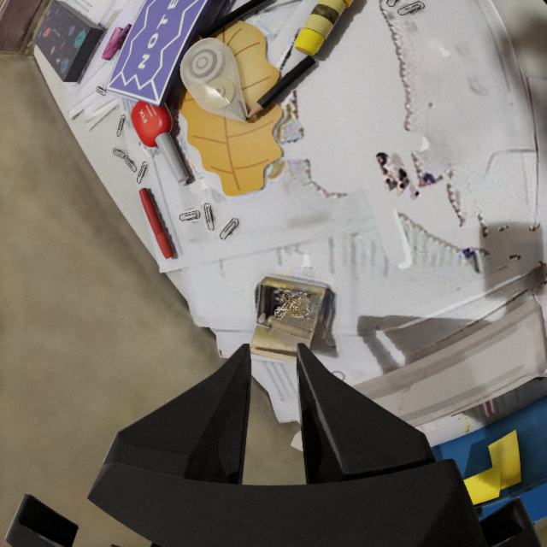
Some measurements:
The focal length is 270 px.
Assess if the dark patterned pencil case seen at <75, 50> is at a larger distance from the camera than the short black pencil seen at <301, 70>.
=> Yes.
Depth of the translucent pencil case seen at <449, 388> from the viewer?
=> 17.3cm.
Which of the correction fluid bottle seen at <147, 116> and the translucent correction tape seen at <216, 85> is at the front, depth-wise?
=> The translucent correction tape.
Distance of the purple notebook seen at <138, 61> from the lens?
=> 16.1cm.
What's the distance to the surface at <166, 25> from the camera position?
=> 14.1cm.
